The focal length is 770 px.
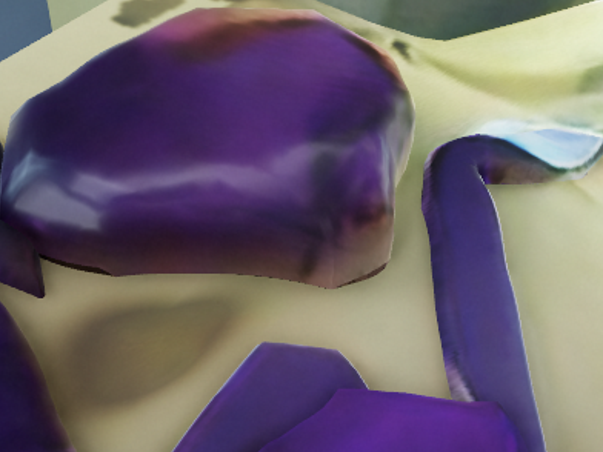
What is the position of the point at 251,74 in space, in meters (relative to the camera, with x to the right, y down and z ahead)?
(-0.028, -0.085, 0.430)

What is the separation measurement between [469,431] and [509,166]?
0.193 metres

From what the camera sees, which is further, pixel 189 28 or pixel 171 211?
pixel 189 28

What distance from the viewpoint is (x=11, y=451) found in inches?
11.19

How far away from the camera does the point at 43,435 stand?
0.308 metres

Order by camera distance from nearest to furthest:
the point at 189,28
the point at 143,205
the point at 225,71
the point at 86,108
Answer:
the point at 143,205, the point at 86,108, the point at 225,71, the point at 189,28

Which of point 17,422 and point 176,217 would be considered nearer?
point 17,422

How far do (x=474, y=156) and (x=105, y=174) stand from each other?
0.221 metres

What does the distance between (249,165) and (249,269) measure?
5.6 cm

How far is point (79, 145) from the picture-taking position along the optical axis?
0.386 m

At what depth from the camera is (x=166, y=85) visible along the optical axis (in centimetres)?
42.1

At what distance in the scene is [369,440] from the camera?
1.070 ft

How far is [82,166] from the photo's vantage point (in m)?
0.379

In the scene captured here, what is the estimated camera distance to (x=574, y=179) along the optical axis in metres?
0.483

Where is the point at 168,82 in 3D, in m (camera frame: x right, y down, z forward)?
(-0.073, -0.079, 0.423)

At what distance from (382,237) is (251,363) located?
101mm

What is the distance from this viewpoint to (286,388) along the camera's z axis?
1.133ft

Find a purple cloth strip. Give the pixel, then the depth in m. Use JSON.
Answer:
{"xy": [496, 345], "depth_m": 0.379}
